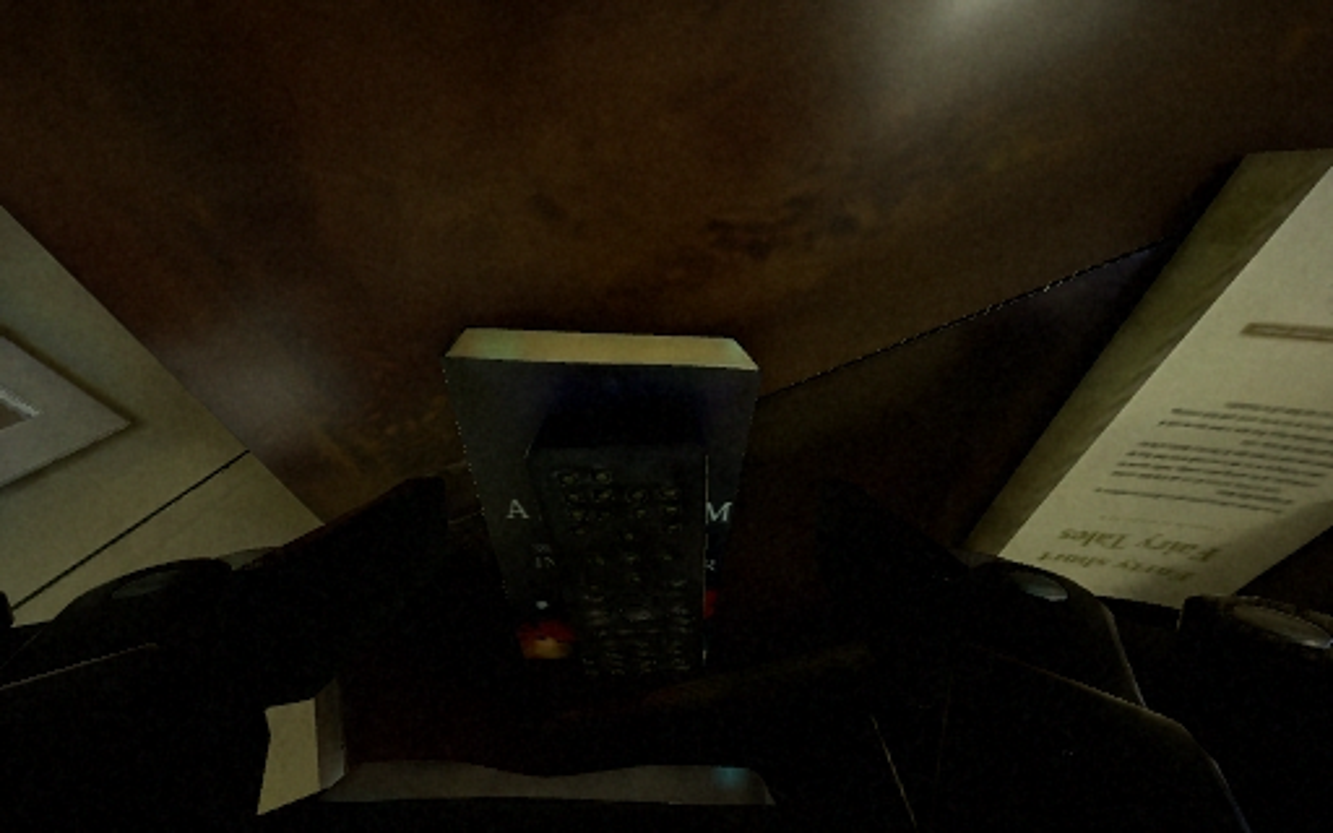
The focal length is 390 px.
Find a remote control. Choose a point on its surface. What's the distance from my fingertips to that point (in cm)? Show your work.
Where the fingertips would meet: at (636, 502), depth: about 10.2 cm
Remote control: at (615, 600), depth: about 15.7 cm
Forward = object depth - fingertip depth = 15.7 - 10.2 = 5.5 cm
Right of the fingertips: about -1.3 cm
Down from the fingertips: about 5.2 cm
Total distance = sqrt(forward^2 + right^2 + down^2) = sqrt(5.5^2 + (-1.3)^2 + 5.2^2) = 7.7 cm
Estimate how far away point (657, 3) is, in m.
0.12
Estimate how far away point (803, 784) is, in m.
0.41
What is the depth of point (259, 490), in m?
0.56
